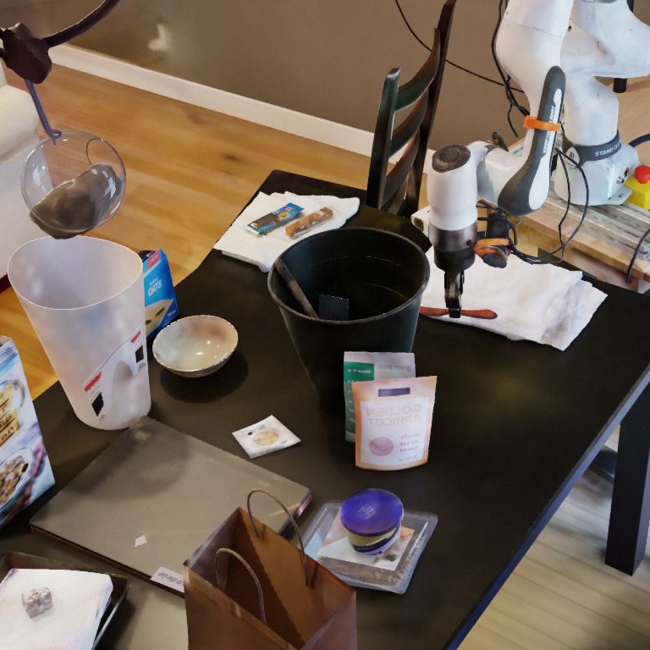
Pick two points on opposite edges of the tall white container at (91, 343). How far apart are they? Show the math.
Actual size ≈ 18.8 cm
Edge pixels: (37, 335), (145, 329)
Size in the image = √((145 − 37)² + (335 − 329)²) = 108 px
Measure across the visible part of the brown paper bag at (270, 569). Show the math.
Actual size ≈ 19.1 cm
Edge pixels: (182, 569), (327, 569)
Size in the image = 327 − 182 = 145 px
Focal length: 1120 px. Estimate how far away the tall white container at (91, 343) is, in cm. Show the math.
Depth = focal length × actual size / size in the image = 1120 × 18.8 / 108 = 195.0 cm
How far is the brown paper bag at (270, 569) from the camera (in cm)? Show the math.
Depth = focal length × actual size / size in the image = 1120 × 19.1 / 145 = 147.5 cm
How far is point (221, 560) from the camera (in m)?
1.580
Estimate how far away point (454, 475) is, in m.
1.923
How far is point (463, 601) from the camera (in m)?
1.723
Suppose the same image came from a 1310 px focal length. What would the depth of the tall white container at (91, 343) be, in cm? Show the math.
Depth = focal length × actual size / size in the image = 1310 × 18.8 / 108 = 228.0 cm
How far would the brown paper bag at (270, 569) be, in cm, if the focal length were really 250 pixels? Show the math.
Depth = focal length × actual size / size in the image = 250 × 19.1 / 145 = 32.9 cm
